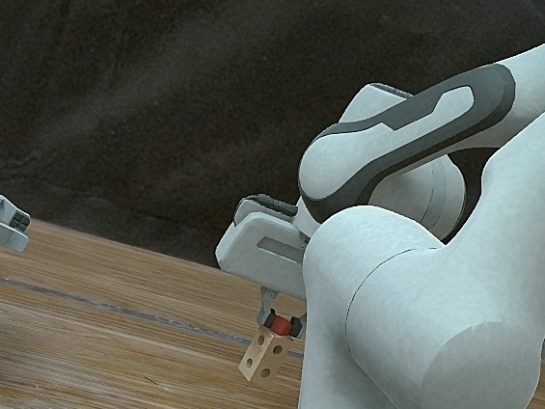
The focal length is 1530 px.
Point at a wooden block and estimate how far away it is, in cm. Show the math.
Pixel: (253, 365)
Edge pixels: (250, 382), (276, 333)
Size in pixels = √((276 − 250)² + (382 − 333)²) = 55 px
True size ≈ 6.3 cm
Distance from the camera = focal length × true size / size in pixels = 1530 × 6.3 / 55 = 175.3 cm
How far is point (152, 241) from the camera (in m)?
2.20
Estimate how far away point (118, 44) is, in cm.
210.7
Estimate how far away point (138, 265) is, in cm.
211.3
